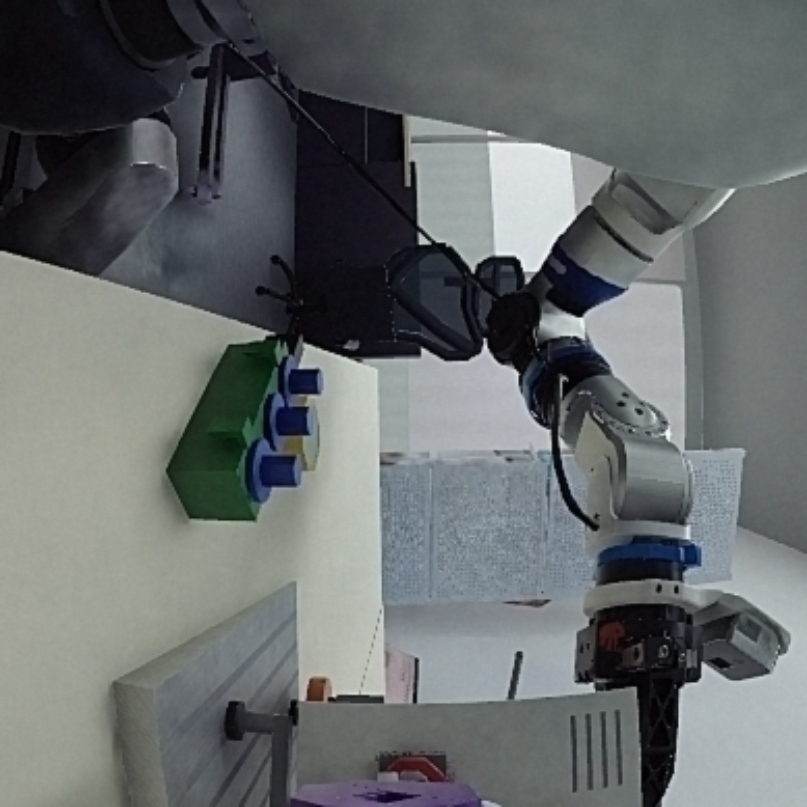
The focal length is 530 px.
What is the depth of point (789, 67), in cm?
10.5
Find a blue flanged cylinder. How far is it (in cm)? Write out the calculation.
Pixel: (266, 463)
Endpoints: (244, 470), (300, 470)
Apparent span = 300 - 244 = 56 px
Actual span ≈ 1.9 cm
Distance = focal length · actual span / apparent span = 530 · 1.9 / 56 = 18.0 cm
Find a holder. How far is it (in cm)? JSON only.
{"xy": [220, 494], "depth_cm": 17.4}
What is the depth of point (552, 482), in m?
1.645
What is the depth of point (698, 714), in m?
1.083
